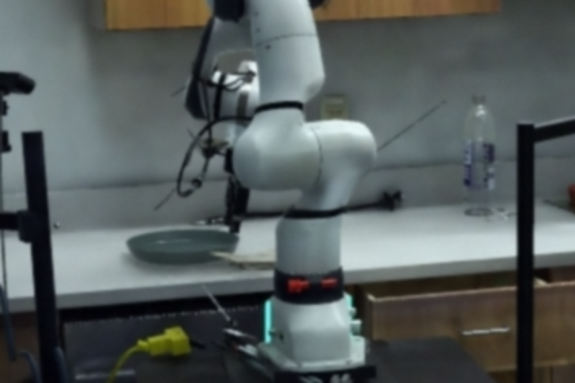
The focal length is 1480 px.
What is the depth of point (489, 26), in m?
3.700
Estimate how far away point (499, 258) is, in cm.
312.8
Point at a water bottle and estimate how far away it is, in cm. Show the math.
Pixel: (479, 157)
Edge pixels: (479, 104), (479, 216)
Size in pixels = 216 − 104 = 112 px
Physical size ≈ 26.9 cm
Depth = focal length × physical size / size in pixels = 1480 × 26.9 / 112 = 355.5 cm
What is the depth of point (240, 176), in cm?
244.4
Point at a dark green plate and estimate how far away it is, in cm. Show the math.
Pixel: (188, 245)
Edge pixels: (127, 247), (237, 247)
Size in pixels = 237 − 127 = 110 px
Physical size ≈ 23.7 cm
Depth = focal length × physical size / size in pixels = 1480 × 23.7 / 110 = 318.9 cm
